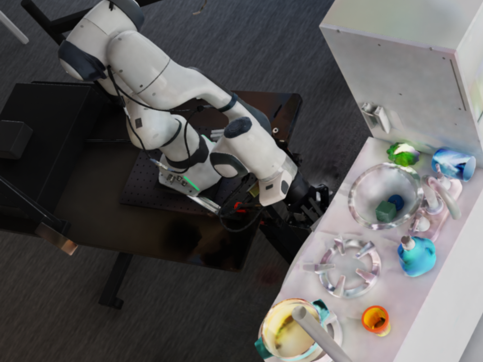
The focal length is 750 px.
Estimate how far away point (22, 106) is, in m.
2.645
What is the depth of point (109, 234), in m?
2.354
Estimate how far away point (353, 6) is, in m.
1.393
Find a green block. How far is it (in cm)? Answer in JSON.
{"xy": [387, 214], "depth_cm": 163.4}
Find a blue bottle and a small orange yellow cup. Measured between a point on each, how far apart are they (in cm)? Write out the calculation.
Blue bottle: at (420, 264), depth ≈ 147.2 cm
Small orange yellow cup: at (380, 323), depth ≈ 149.9 cm
Gap across the image ≈ 14.1 cm
Depth gap = 149.9 − 147.2 = 2.7 cm
Total distance = √(gap across the image² + depth gap²) = √(14.1² + 2.7²) = 14.4 cm
